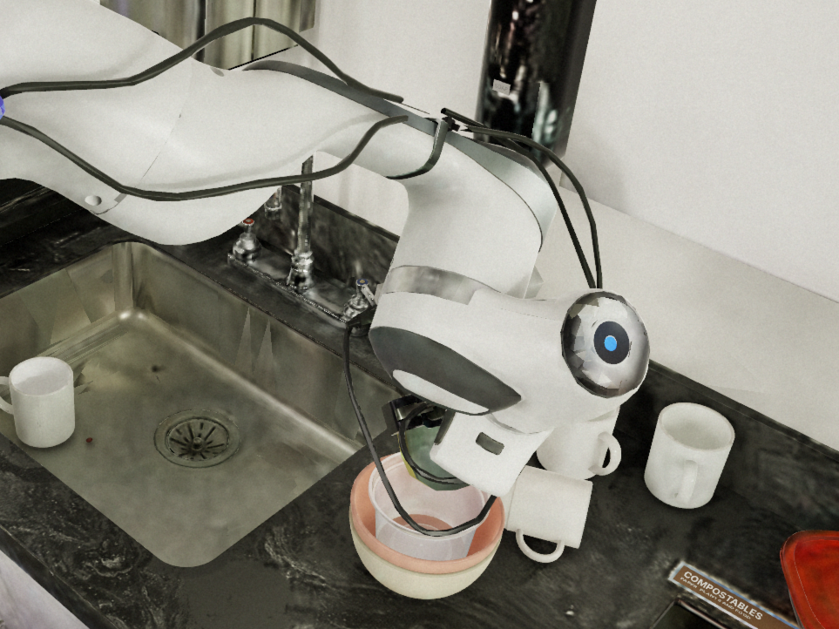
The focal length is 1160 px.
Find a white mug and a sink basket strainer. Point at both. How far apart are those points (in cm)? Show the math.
White mug: pixel (39, 409), depth ≈ 146.3 cm
Sink basket strainer: pixel (193, 446), depth ≈ 154.6 cm
Offset across the image ≈ 19.6 cm
Depth offset = 154.6 − 146.3 = 8.3 cm
Straight-line distance = √(offset across the image² + depth offset²) = √(19.6² + 8.3²) = 21.3 cm
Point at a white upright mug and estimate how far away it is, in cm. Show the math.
Pixel: (696, 456)
Edge pixels: (670, 505), (703, 406)
Apparent size = √((703 − 670)² + (505 − 406)²) = 104 px
Actual size ≈ 11.4 cm
Distance from the camera = focal length × actual size / apparent size = 1160 × 11.4 / 104 = 127.2 cm
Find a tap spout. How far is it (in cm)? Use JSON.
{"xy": [305, 191], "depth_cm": 147.7}
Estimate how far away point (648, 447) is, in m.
1.34
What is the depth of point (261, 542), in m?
1.19
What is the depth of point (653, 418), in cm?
132.5
